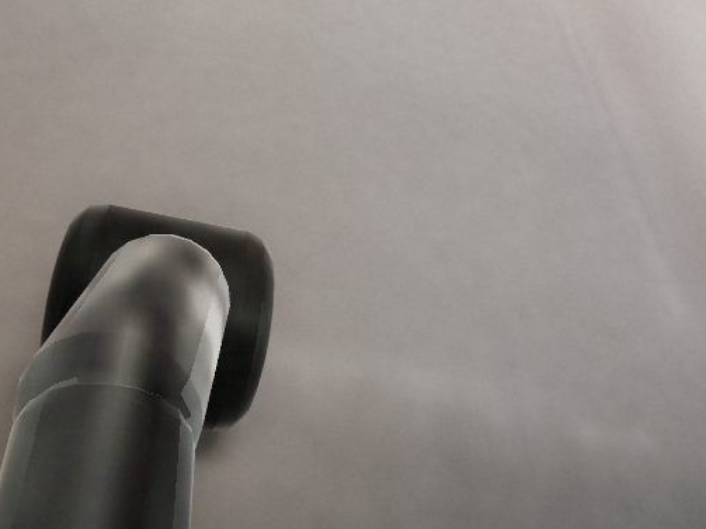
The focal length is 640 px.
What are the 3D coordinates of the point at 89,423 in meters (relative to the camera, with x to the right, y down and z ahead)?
(-0.028, 0.017, 0.067)

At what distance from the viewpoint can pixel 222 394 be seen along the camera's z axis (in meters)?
0.134

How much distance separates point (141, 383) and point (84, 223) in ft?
0.231

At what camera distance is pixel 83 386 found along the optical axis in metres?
0.070

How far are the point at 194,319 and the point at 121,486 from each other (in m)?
0.030

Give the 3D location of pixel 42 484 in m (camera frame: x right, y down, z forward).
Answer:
(-0.031, 0.022, 0.062)

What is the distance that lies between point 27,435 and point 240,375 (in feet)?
0.222

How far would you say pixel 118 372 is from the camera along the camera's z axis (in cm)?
7.3

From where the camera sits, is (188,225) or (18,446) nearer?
(18,446)

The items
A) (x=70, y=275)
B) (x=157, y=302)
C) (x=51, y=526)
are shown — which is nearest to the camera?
(x=51, y=526)

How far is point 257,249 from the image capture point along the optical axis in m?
0.144

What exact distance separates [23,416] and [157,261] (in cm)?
3.4

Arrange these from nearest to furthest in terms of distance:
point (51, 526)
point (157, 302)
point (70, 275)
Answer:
point (51, 526) → point (157, 302) → point (70, 275)

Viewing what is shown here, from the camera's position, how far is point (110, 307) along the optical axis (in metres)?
0.082

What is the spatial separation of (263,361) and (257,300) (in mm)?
14

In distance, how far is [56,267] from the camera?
127 mm

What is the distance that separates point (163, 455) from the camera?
0.229ft

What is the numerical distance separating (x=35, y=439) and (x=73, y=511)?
0.010 m

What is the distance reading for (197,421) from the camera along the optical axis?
0.079m

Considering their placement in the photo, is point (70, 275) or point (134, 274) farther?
point (70, 275)

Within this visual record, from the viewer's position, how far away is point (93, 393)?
70 millimetres

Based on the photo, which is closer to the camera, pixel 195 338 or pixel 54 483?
pixel 54 483

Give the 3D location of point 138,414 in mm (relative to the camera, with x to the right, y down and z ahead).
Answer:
(-24, 17, 70)
